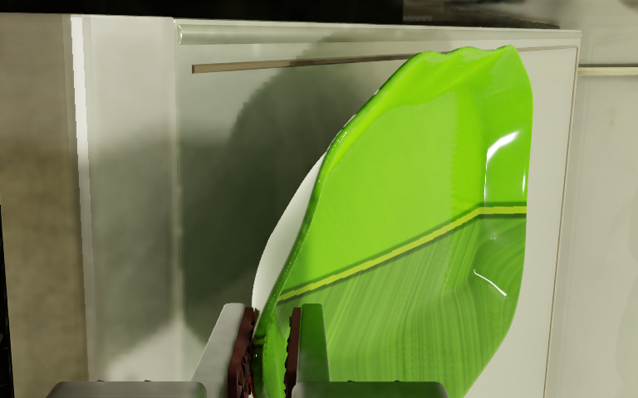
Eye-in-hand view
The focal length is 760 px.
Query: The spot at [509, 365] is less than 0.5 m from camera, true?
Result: No
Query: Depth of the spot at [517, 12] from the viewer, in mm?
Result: 723
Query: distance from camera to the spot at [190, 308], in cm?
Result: 23
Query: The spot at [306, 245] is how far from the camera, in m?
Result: 0.23
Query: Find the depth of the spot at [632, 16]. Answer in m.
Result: 0.67
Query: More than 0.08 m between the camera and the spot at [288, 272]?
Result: Yes
